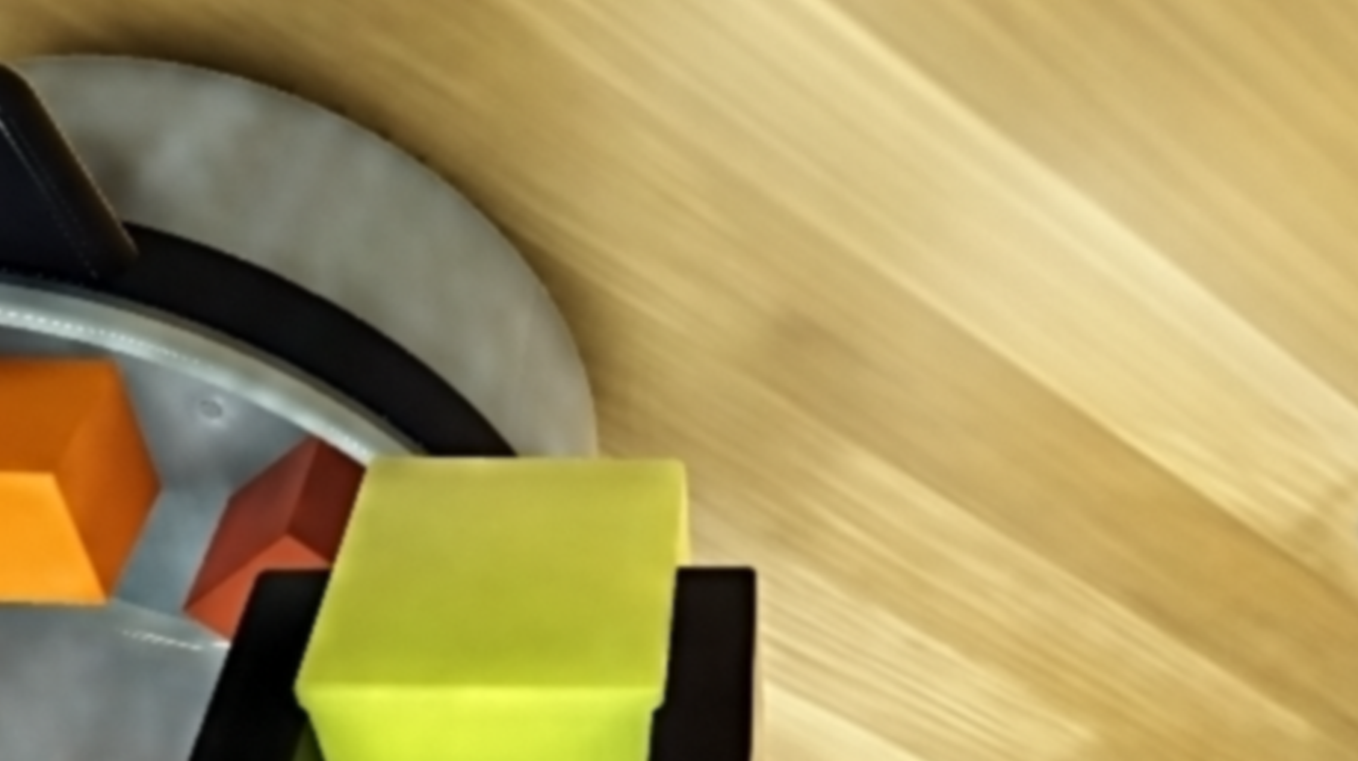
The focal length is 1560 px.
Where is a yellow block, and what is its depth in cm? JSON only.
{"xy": [485, 617], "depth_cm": 11.4}
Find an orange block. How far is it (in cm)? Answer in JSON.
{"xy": [48, 435], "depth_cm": 21.8}
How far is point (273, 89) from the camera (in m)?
0.199
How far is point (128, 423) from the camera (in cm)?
23.5
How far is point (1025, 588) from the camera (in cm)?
26.6
